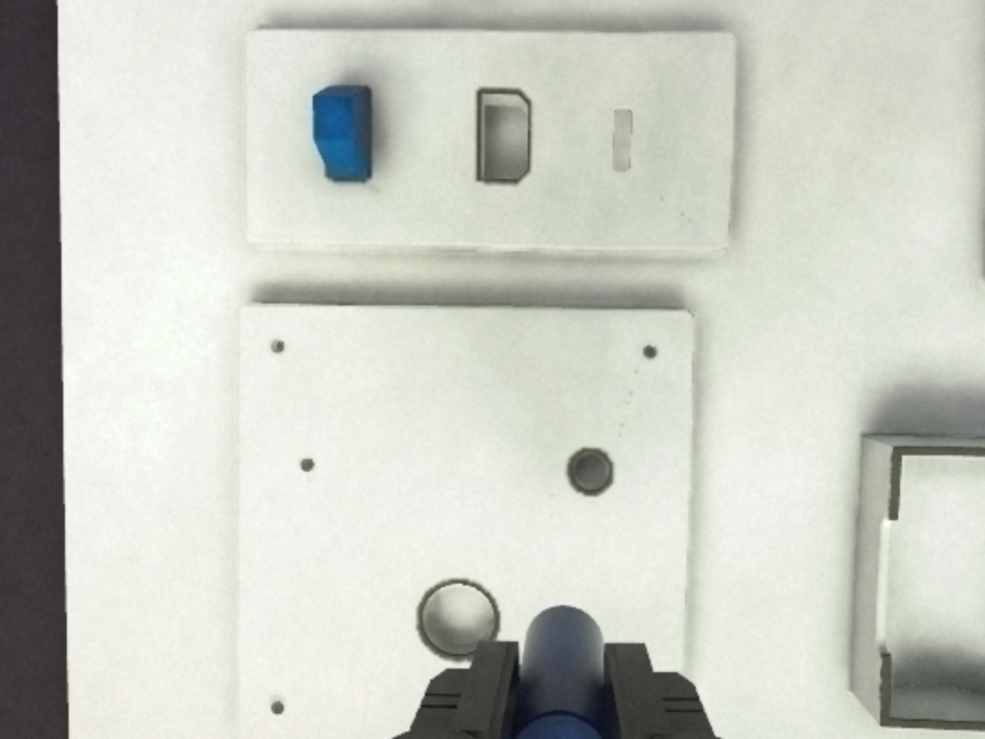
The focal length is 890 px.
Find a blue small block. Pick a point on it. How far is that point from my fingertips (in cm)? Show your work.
Where the fingertips would meet: at (561, 714), depth ~ 14.5 cm
Blue small block: at (340, 147), depth ~ 19.8 cm
Ahead = object depth - fingertip depth = 19.8 - 14.5 = 5.3 cm
Right of the fingertips ~ -4.7 cm
Down from the fingertips ~ -10.8 cm
Distance = sqrt(ahead**2 + right**2 + down**2) = sqrt(5.3**2 + (-4.7)**2 + (-10.8)**2) = 12.9 cm
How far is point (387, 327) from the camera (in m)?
0.21
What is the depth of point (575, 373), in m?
0.21
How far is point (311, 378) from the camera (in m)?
0.21
